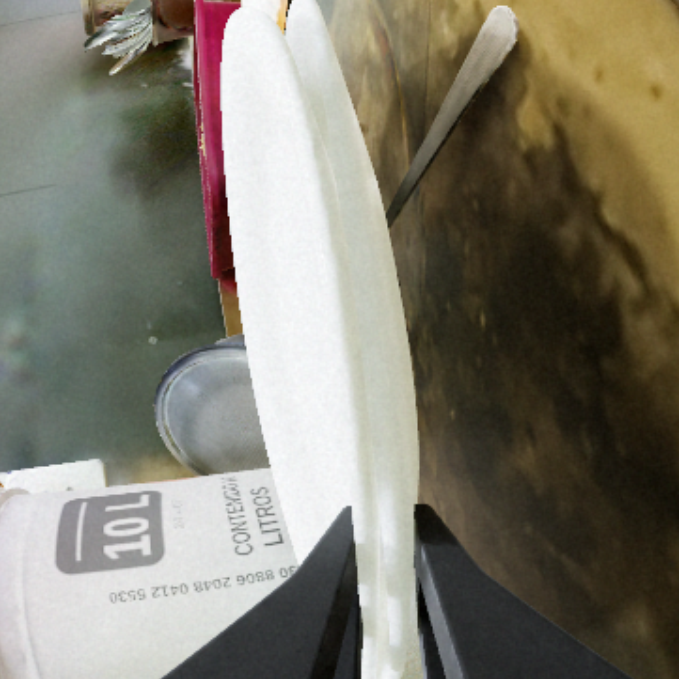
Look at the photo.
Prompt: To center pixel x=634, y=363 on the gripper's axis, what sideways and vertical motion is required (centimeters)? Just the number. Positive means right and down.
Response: 5.9, -2.4

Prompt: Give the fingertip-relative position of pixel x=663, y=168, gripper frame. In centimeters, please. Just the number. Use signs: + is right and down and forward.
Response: 5.9, -7.0, 2.6

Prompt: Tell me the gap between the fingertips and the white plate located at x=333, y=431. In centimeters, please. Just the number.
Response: 5.7

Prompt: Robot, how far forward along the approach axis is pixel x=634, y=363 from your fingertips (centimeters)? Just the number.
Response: 2.6

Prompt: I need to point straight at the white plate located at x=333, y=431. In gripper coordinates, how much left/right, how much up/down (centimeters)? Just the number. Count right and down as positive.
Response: -1.5, 1.0

